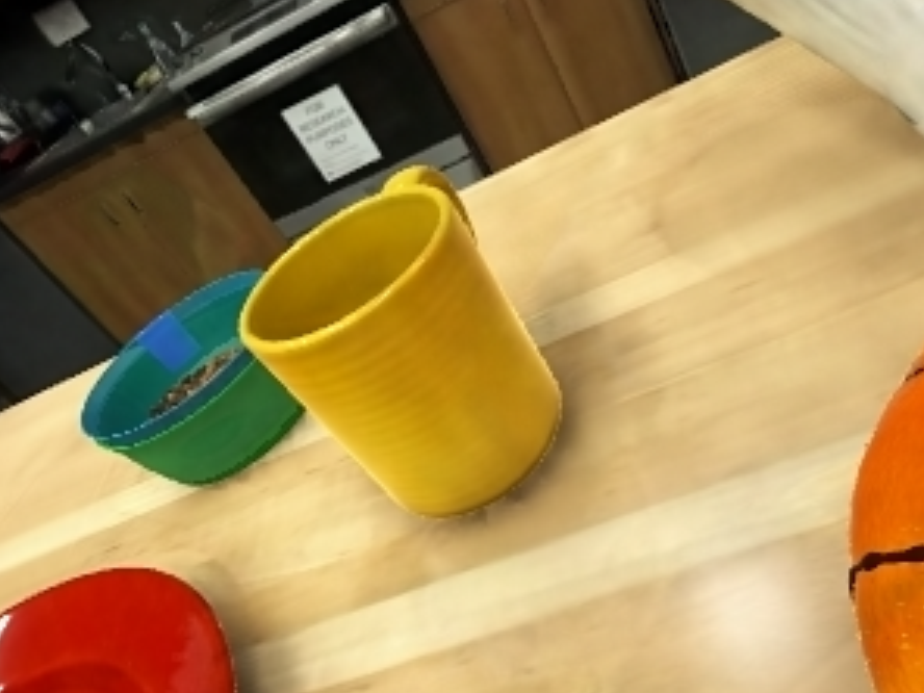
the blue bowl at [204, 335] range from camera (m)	0.455
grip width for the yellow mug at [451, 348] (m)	0.081
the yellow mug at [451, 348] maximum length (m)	0.126
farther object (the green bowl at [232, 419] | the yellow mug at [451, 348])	green bowl
